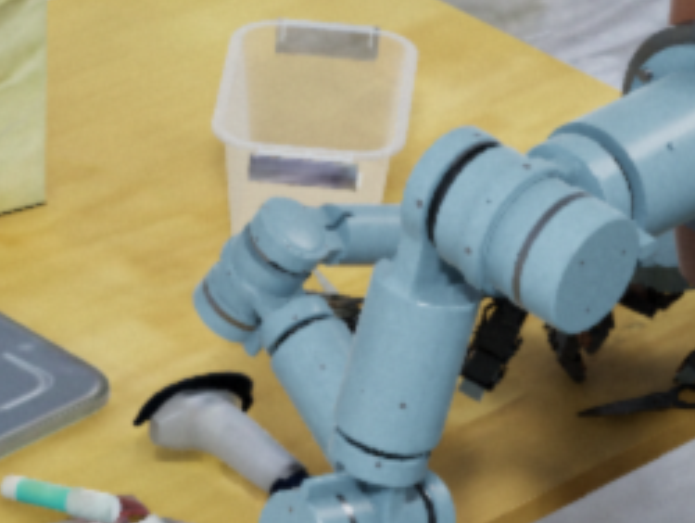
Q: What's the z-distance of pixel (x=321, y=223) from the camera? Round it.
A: 3.6 meters
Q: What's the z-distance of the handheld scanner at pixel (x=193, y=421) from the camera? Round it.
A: 3.7 meters
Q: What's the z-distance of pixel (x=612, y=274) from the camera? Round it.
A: 3.3 meters
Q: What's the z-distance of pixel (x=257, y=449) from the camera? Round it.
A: 3.7 meters
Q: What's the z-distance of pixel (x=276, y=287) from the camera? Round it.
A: 3.5 meters
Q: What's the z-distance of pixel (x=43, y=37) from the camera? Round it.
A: 4.0 meters
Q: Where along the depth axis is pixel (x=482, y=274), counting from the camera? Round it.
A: 3.3 meters
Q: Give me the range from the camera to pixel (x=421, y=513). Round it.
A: 3.4 meters
